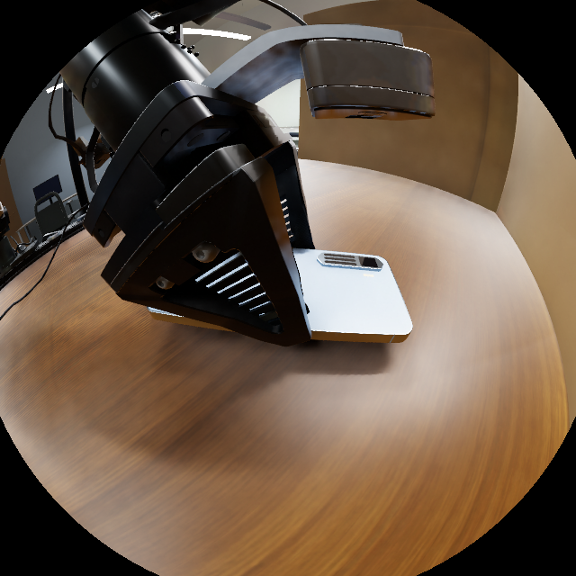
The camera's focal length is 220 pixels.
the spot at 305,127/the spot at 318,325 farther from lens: The spot at 305,127.
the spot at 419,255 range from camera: 0.195 meters.
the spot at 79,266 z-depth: 0.194 meters.
